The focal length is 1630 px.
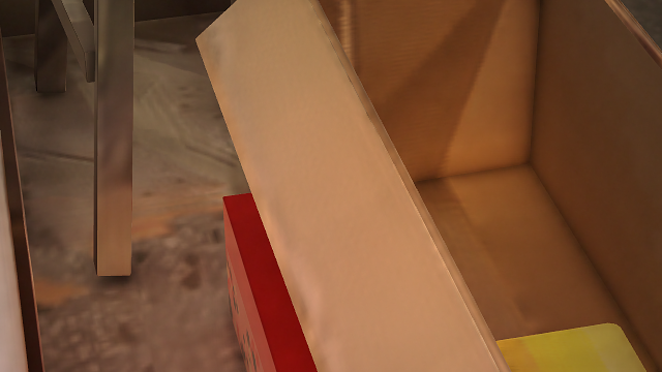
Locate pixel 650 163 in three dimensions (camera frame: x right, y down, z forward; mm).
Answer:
(213, -15, 1086)

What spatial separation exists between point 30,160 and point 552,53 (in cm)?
57.2

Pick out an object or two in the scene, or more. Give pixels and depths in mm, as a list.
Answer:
- wooden stool [113,56]: 1336 mm

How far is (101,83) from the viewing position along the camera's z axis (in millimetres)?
1342

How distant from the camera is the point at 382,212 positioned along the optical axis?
93.2cm

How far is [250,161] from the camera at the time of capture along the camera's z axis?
1.05m

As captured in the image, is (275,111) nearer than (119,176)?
Yes

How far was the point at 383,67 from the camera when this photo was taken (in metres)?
1.25

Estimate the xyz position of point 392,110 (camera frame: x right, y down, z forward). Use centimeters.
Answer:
(4.8, -5.9, 127.5)

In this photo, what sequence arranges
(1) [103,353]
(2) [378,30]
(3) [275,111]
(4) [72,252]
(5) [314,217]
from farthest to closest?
(4) [72,252] → (1) [103,353] → (2) [378,30] → (3) [275,111] → (5) [314,217]

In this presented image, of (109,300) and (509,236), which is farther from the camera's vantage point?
(109,300)

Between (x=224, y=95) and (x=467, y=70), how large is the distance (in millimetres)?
234

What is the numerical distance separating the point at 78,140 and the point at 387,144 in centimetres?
69.5

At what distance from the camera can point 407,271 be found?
34.95 inches

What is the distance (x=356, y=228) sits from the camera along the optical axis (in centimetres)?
93.9

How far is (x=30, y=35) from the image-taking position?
177.8 centimetres

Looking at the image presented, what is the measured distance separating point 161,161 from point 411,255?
2.330 feet

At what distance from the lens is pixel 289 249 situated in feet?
3.19
